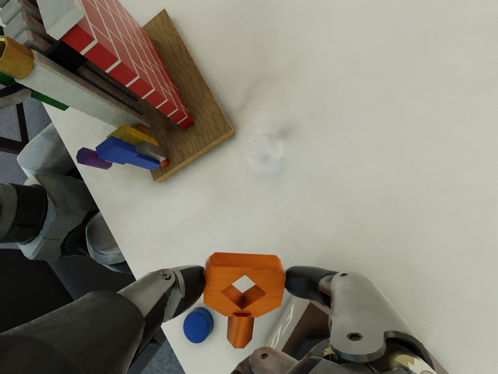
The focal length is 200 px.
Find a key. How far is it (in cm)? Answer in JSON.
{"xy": [224, 265], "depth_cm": 8.3}
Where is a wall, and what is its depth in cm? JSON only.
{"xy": [142, 67], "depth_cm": 17.7}
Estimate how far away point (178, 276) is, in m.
0.073
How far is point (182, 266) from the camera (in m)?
0.081
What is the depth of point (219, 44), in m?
0.263
